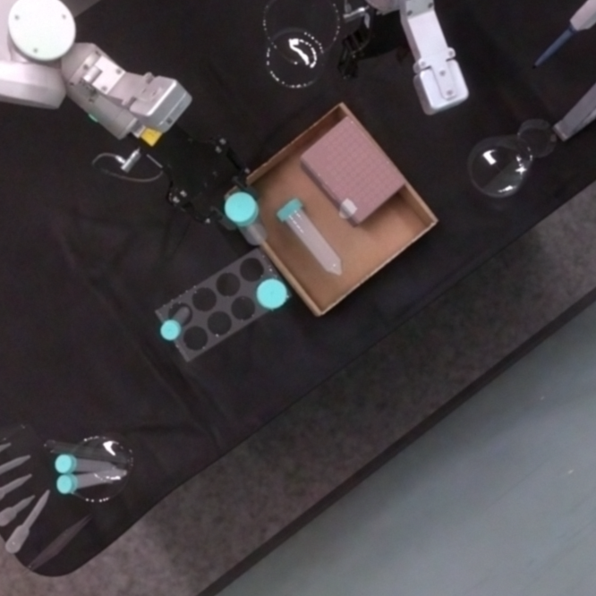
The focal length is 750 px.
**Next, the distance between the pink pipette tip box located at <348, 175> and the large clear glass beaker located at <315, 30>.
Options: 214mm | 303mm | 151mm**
214mm

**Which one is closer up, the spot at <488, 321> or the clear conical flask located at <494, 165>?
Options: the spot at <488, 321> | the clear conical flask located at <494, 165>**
the clear conical flask located at <494, 165>

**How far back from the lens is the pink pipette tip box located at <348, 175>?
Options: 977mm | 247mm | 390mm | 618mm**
977mm

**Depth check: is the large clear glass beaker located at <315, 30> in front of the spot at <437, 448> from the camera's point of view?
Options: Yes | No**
Yes

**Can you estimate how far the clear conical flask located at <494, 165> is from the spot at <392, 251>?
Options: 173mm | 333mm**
173mm

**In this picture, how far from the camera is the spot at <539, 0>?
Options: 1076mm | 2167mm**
1076mm

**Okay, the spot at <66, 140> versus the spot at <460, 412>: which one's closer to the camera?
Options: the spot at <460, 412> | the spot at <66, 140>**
the spot at <66, 140>

